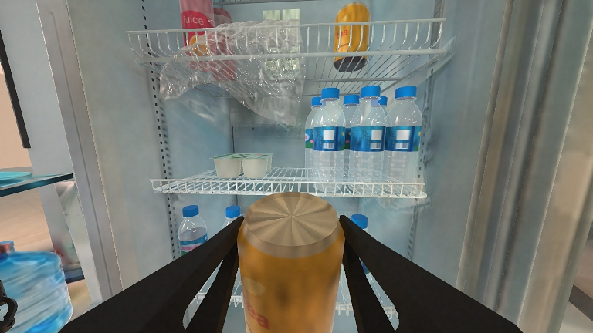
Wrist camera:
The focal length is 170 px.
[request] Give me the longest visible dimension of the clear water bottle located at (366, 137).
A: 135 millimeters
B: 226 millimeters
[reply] A: 135 millimeters
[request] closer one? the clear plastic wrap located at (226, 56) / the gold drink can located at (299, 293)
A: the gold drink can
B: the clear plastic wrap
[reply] A: the gold drink can
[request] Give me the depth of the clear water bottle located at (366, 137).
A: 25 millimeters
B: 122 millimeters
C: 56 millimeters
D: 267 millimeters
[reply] D: 267 millimeters
